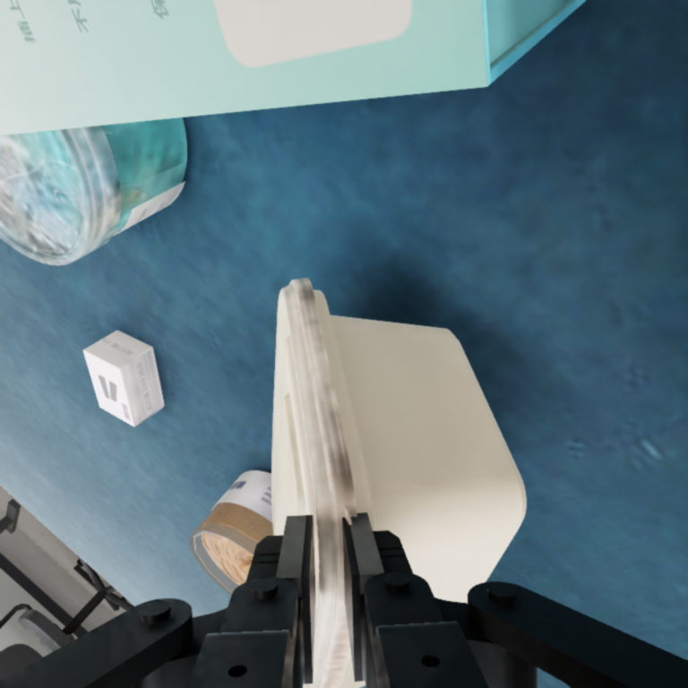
Camera distance of the small white box at (121, 378), in cm? Return JSON.
Answer: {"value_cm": 37.2}
Does the point at (193, 683) appear closer to the camera than the point at (305, 682) in this picture? Return JSON.
Answer: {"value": true}
Determine whether the point at (425, 645) is located at a distance greater than 4 centimetres from the camera. Return JSON.
Answer: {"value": true}
What distance separates the point at (159, 194) from the camera, in cm? Return JSON.
Answer: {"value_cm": 26.6}
Give the depth of the point at (517, 635) relative to the camera. Give it in cm. Return JSON.
Answer: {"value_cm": 9.2}
What's the camera depth reading for the point at (331, 61), in cm? Return JSON.
Answer: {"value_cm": 10.9}
Where along the depth axis is the point at (471, 509), counting from the camera, in cm? Return JSON.
Answer: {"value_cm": 16.9}
